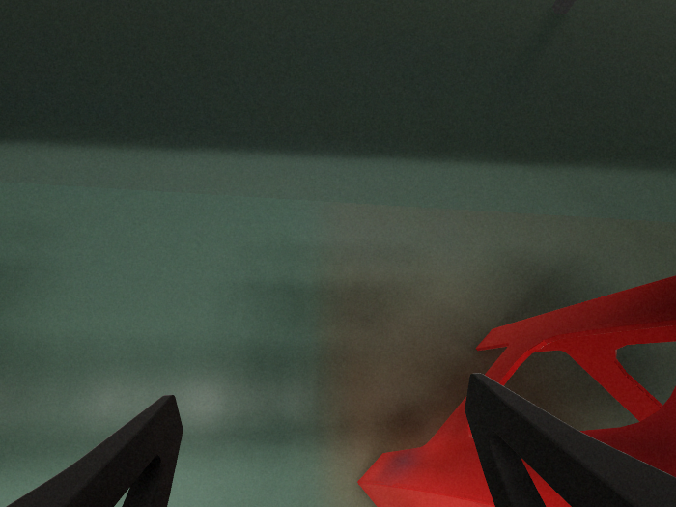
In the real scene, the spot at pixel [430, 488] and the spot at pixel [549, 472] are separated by 40.0 centimetres, point to point.
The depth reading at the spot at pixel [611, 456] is 6.6 centimetres.
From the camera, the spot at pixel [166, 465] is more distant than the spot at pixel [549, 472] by 2.4 centimetres.
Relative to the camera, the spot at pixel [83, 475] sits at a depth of 6.8 centimetres.
